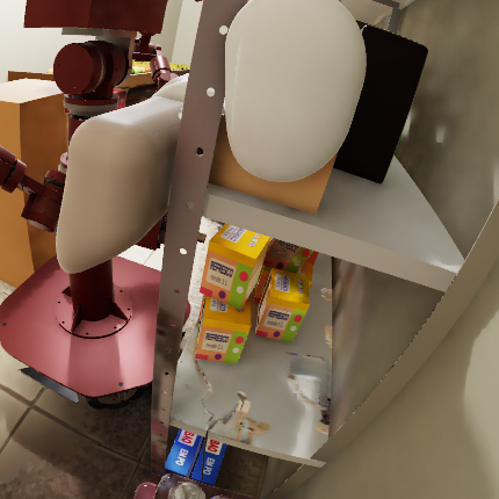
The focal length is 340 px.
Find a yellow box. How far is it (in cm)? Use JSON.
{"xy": [280, 299], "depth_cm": 64.6}
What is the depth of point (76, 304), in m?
0.906
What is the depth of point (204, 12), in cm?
21.4
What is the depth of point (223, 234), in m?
0.573
